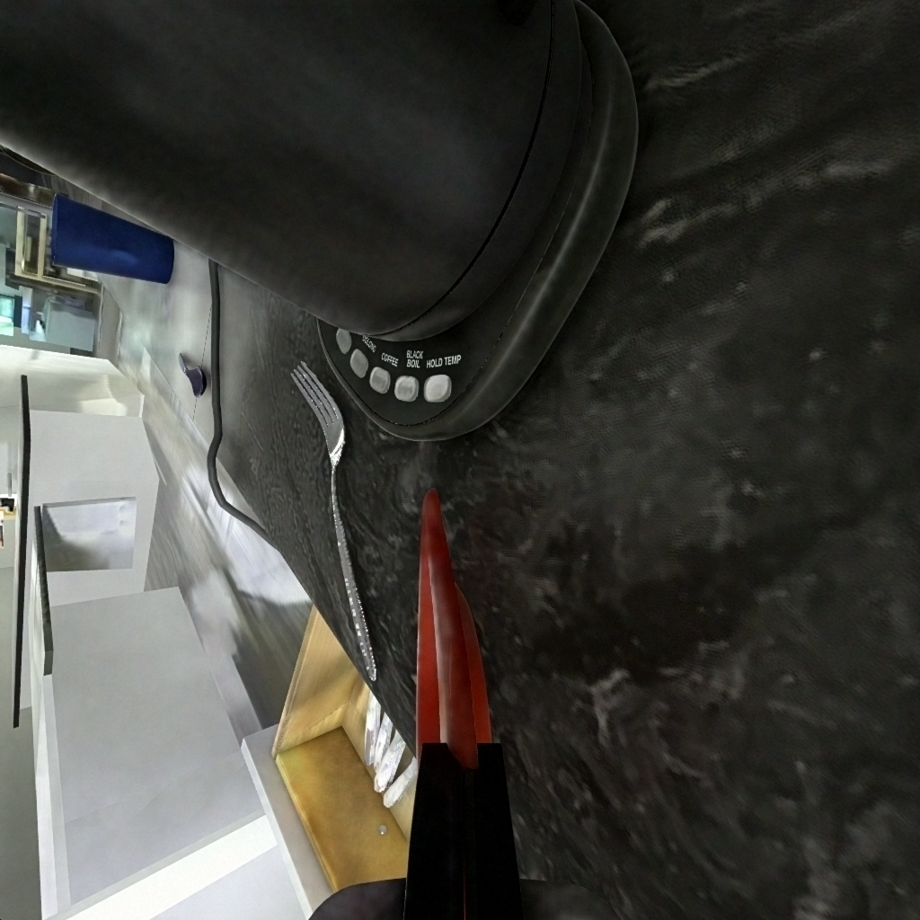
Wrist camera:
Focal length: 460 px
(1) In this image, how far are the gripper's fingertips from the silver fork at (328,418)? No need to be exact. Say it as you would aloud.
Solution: Ten inches
